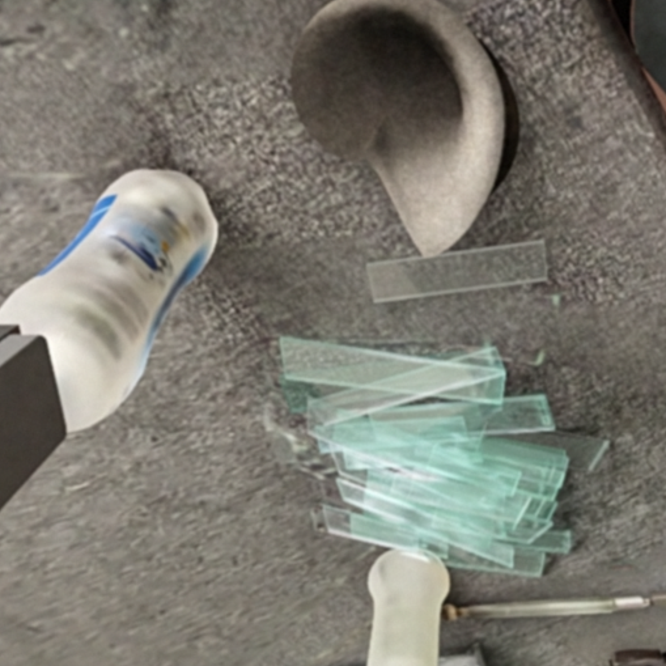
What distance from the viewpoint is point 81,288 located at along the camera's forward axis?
14.35 inches

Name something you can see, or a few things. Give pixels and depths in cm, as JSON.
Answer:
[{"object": "glass cutter", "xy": [664, 597], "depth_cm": 60.0}, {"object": "white water bottle", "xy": [151, 221], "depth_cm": 43.5}, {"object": "glass strip", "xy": [334, 372], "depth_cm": 53.6}]

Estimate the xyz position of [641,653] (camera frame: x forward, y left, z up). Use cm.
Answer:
(63.2, -24.3, -25.3)

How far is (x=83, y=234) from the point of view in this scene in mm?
421

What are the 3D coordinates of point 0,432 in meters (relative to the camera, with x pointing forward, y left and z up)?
(0.076, 0.027, -0.009)

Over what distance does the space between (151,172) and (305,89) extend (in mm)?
94

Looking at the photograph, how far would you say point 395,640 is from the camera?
21.31 inches

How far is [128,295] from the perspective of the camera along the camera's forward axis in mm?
381

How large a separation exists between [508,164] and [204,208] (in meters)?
0.165

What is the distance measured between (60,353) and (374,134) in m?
0.200

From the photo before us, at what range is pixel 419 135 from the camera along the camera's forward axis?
17.71 inches

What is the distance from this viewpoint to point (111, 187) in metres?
0.466

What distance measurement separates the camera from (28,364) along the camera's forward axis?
81 mm

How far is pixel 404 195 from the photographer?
1.529 feet
